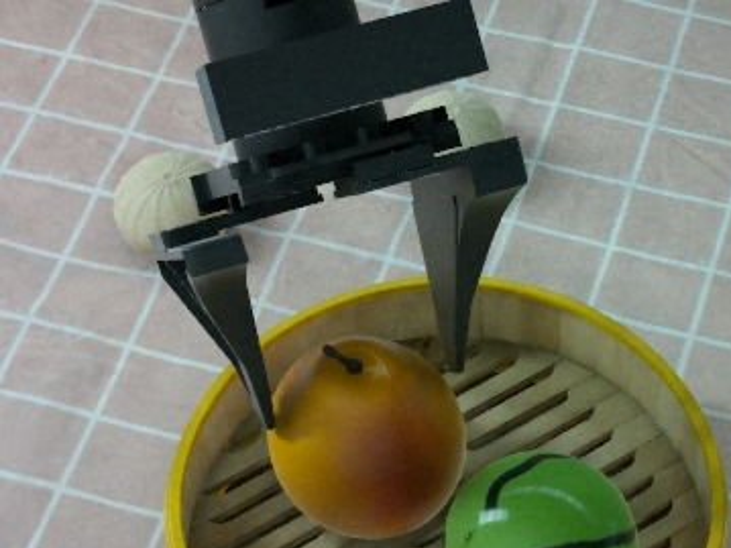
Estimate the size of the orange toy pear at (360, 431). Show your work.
Real size ≈ 8.1 cm
Opposite edges: (294, 364), (439, 510)
Apparent size = √((439 − 294)² + (510 − 364)²) = 206 px
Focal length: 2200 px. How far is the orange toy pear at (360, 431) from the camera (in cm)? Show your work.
Distance from the camera = focal length × real size / apparent size = 2200 × 8.1 / 206 = 86.5 cm
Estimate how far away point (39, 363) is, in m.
0.97
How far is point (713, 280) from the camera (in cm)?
100.6
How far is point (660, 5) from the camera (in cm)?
110.7
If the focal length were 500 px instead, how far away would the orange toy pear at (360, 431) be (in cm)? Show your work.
Distance from the camera = focal length × real size / apparent size = 500 × 8.1 / 206 = 19.7 cm
